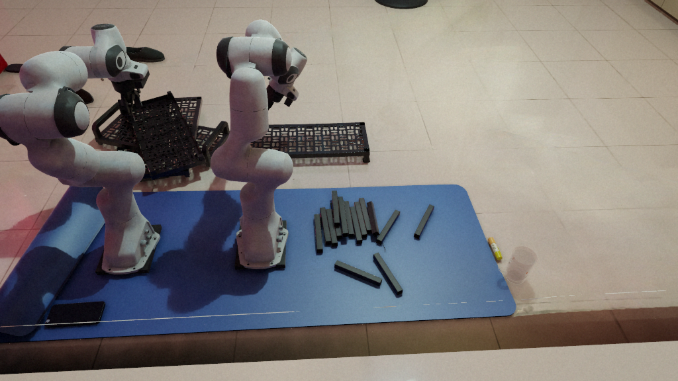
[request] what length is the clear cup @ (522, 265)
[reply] 0.13 meters
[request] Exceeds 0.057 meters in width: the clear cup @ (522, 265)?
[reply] yes
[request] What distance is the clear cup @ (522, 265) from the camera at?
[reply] 1.45 meters
